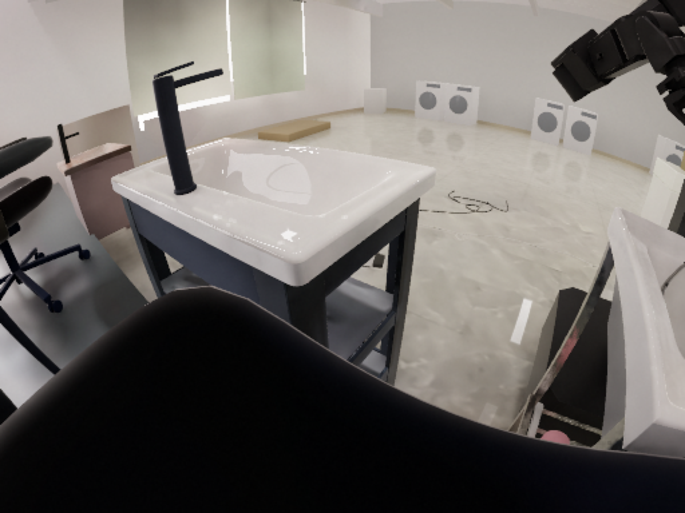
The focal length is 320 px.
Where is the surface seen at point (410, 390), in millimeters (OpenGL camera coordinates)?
(234, -467, -1024)

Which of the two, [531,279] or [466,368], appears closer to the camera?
[466,368]

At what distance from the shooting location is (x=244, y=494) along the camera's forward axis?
138mm

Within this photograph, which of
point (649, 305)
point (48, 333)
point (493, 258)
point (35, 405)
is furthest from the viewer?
point (493, 258)

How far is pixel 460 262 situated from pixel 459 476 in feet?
5.391

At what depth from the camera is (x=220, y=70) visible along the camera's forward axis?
1.596 feet

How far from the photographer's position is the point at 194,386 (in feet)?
0.611

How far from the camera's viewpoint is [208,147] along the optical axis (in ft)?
2.812

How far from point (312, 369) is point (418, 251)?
5.351 ft

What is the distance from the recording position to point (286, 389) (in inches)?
7.99

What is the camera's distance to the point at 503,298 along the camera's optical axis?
55.61 inches

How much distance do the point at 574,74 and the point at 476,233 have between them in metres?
1.580

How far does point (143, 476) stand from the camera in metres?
0.131

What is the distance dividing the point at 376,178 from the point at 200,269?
375 mm

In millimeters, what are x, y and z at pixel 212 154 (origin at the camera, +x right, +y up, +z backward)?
(-383, 300, -850)

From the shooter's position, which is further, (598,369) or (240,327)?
(598,369)

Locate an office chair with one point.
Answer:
(15, 197)

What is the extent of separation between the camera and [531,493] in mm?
130
